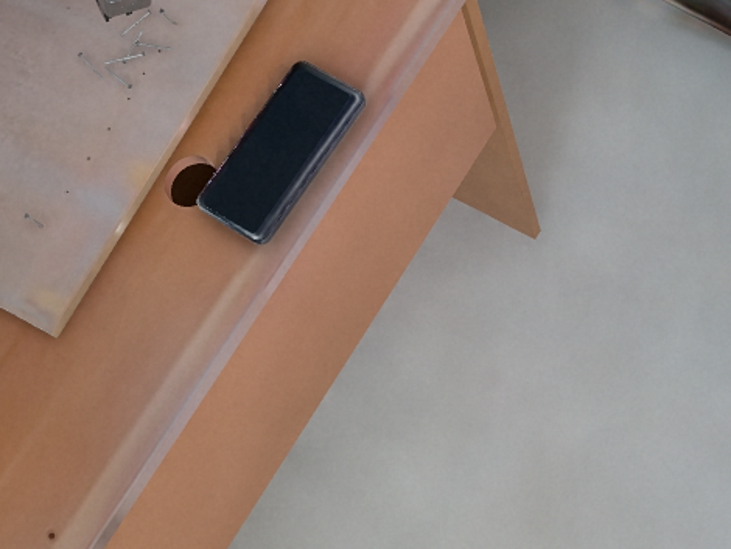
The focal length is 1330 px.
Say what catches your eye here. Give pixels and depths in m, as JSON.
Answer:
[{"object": "black phone", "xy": [294, 132], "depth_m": 1.175}]

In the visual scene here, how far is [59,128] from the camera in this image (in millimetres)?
1236

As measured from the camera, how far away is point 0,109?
125.8 cm

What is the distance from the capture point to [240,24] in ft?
4.038

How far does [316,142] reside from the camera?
45.93 inches

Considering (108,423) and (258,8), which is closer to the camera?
(108,423)

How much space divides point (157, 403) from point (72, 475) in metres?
0.093

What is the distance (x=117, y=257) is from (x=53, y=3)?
274 mm

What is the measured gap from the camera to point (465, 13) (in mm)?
1312

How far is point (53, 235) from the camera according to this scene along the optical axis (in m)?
1.199

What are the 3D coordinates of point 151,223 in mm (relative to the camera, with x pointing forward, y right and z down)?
(1195, -191, -46)

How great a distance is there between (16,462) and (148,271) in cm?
19.9

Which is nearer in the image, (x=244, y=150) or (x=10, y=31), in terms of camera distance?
(x=244, y=150)

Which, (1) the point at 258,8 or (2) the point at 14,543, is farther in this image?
(1) the point at 258,8

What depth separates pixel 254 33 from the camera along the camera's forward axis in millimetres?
1239

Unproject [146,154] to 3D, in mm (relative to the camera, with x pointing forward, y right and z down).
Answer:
(1205, -197, -108)

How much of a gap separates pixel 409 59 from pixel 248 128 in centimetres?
15.7

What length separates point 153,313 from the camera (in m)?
1.164
